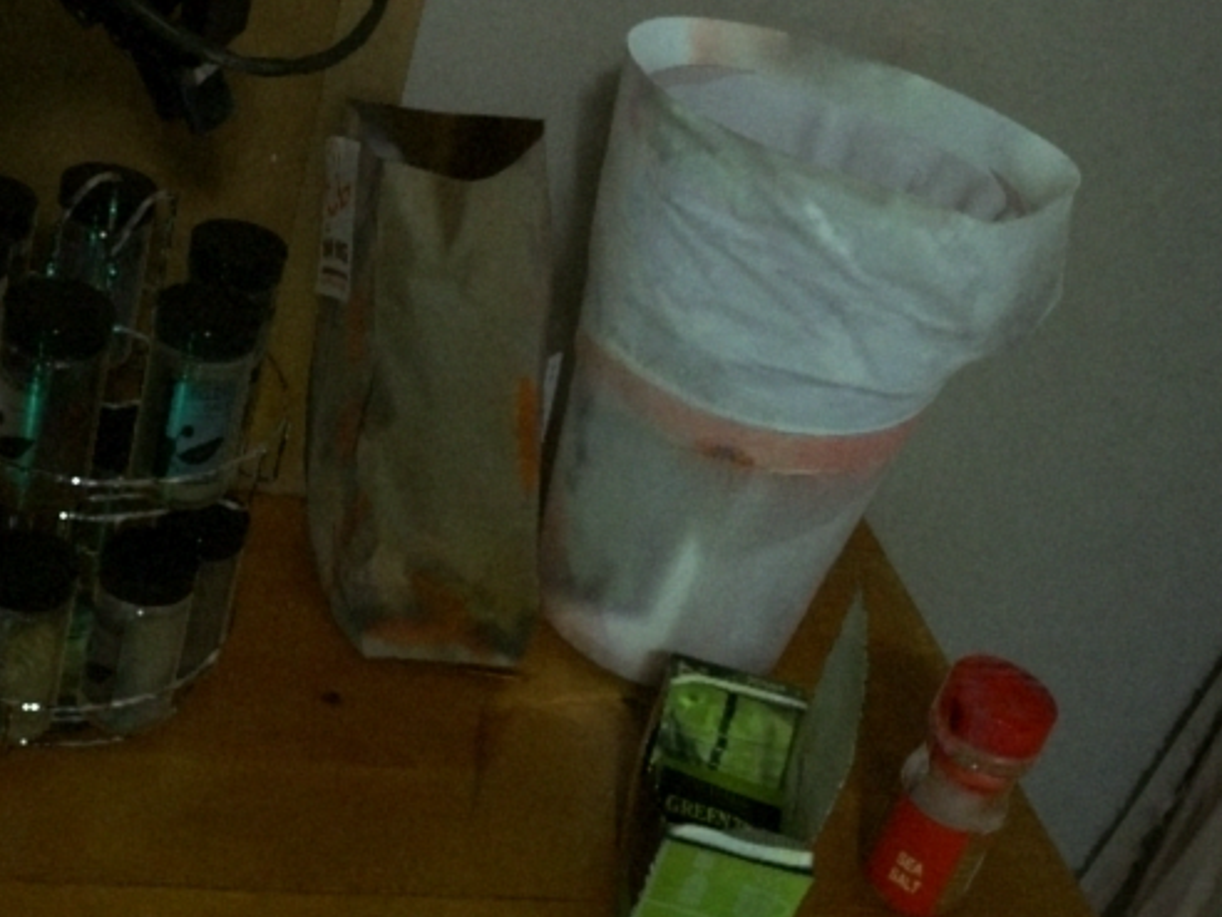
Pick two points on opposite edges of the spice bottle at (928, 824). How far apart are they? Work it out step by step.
Actual size ≈ 5.2 cm
Edge pixels: (886, 803), (984, 854)
Size in the image = sqrt((984 - 886)^2 + (854 - 803)^2) = 110 px
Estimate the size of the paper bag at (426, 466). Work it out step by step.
Actual size ≈ 29.5 cm
Edge pixels: (411, 658), (454, 112)
Size in the image = sqrt((454 - 411)^2 + (658 - 112)^2) = 548 px
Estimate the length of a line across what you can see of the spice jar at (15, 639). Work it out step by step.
Actual size ≈ 7.6 cm
Edge pixels: (5, 700), (34, 529)
Size in the image = sqrt((34 - 5)^2 + (700 - 529)^2) = 173 px
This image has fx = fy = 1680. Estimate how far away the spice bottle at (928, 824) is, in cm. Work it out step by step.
Depth = focal length * actual size / size in the image = 1680 * 5.2 / 110 = 79.4 cm
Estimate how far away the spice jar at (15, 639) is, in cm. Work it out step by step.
Depth = focal length * actual size / size in the image = 1680 * 7.6 / 173 = 73.8 cm
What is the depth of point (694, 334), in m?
0.826
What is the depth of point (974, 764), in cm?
79.3
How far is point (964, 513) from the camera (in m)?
1.324
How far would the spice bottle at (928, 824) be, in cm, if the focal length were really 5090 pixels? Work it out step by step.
Depth = focal length * actual size / size in the image = 5090 * 5.2 / 110 = 240.6 cm
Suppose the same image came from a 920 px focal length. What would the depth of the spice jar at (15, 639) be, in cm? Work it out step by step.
Depth = focal length * actual size / size in the image = 920 * 7.6 / 173 = 40.4 cm
